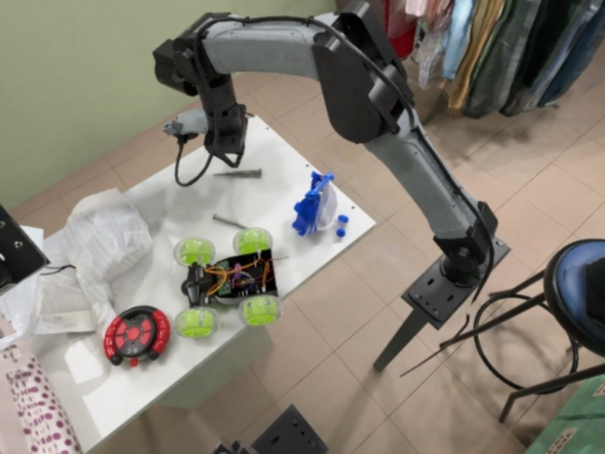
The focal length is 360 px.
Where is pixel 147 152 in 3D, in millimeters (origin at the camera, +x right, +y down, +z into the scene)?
(-910, -438, 2122)

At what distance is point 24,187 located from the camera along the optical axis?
1.931 metres

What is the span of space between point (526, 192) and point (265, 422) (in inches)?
65.96

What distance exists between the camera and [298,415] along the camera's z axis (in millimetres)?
534

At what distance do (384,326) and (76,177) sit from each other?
184.7 cm

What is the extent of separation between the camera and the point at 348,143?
209.3 cm

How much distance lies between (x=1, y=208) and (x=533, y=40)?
5.838 ft

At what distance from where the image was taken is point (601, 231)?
1742 millimetres

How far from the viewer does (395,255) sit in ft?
5.654

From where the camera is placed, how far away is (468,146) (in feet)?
6.706

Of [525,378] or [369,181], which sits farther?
[369,181]

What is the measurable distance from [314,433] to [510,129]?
214.9 cm

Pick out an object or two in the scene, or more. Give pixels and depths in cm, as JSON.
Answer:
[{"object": "black metal stool", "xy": [577, 254], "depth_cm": 91.4}, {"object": "white paper label", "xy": [85, 323], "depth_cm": 60.7}, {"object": "toy car", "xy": [266, 304], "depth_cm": 55.1}, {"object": "white plastic bag", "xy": [100, 236], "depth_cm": 59.3}, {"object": "blue shell", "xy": [317, 212], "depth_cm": 61.4}]

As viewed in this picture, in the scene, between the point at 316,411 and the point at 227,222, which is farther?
the point at 316,411

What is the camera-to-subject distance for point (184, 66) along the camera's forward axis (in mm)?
494

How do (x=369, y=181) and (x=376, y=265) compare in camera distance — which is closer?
(x=376, y=265)

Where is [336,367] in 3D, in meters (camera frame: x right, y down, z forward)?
(0.141, 0.578, 1.483)

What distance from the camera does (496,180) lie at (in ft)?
6.295
